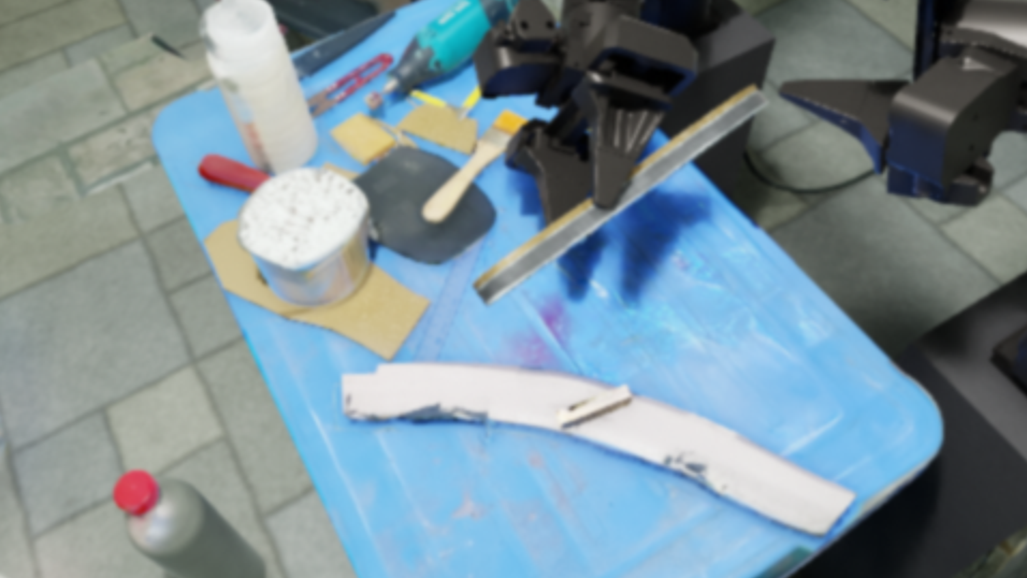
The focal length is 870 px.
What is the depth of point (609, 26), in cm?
51.2
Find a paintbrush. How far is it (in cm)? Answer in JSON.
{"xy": [432, 213], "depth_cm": 74.6}
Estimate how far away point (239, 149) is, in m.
0.82
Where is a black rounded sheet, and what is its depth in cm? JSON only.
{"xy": [475, 213], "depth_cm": 75.2}
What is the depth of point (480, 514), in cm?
60.1
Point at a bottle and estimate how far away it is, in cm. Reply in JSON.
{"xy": [183, 548], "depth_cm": 85.5}
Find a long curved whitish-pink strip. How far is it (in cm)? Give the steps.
Location: (733, 463)
Edges: (376, 373), (857, 496)
Span in pixels = √((857 - 376)² + (496 - 373)²) = 496 px
True span ≈ 34.8 cm
Distance = focal length · true span / span in pixels = 870 · 34.8 / 496 = 61.0 cm
